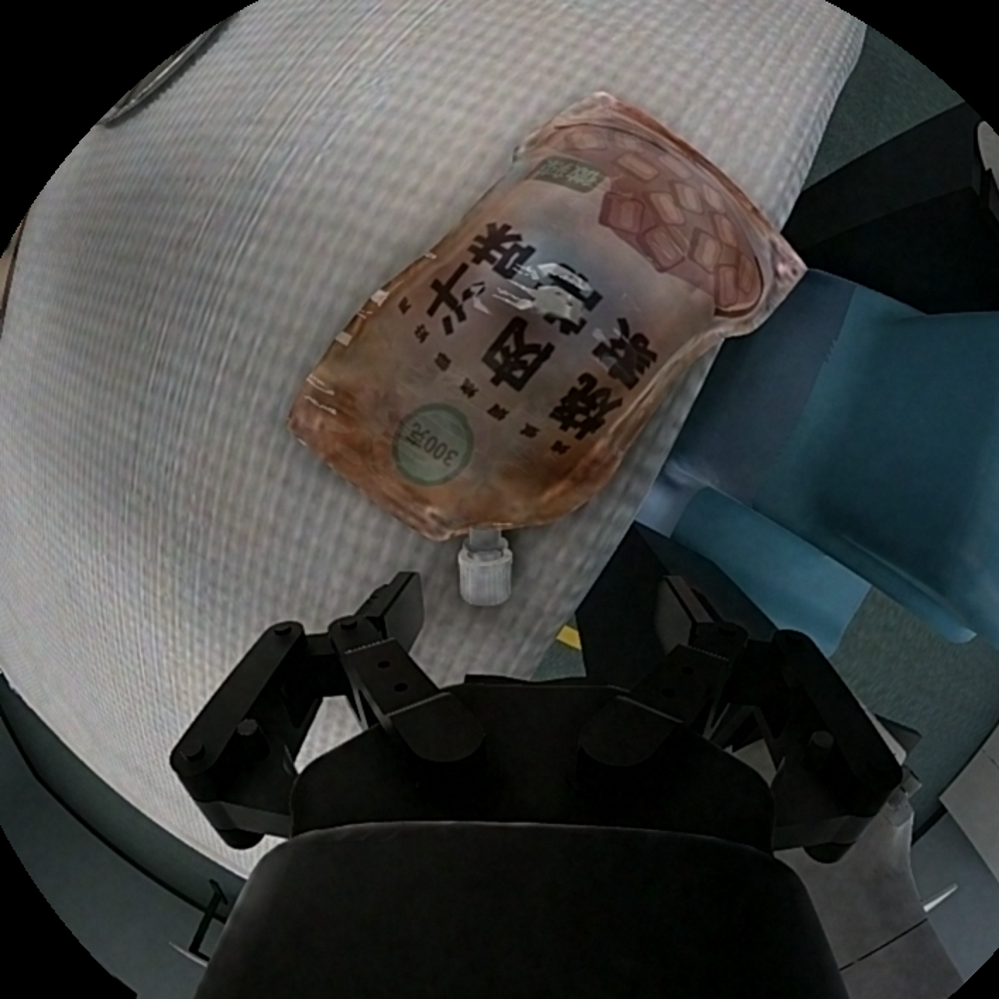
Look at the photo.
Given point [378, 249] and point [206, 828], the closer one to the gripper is point [378, 249].
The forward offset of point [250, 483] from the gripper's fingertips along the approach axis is 0.7 cm.
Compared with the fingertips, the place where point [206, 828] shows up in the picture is lower.
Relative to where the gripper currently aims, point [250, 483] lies 12.3 cm to the left and 4.3 cm up.
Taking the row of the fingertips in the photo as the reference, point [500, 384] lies above it.
